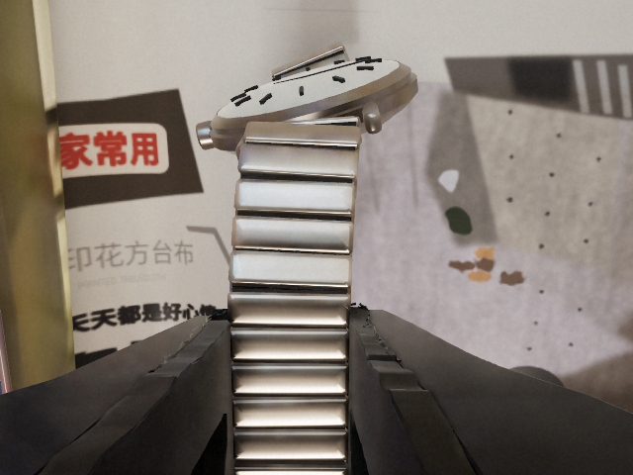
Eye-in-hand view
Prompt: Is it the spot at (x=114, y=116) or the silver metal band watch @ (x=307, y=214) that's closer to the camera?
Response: the silver metal band watch @ (x=307, y=214)

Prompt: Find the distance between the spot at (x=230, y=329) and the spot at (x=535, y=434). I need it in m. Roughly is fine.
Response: 0.05 meters

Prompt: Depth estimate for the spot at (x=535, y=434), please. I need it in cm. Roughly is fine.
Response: 4 centimeters

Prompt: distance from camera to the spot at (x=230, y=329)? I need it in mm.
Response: 87 millimeters

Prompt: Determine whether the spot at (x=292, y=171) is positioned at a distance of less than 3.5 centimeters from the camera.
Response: no

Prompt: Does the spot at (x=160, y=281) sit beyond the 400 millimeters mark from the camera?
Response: no

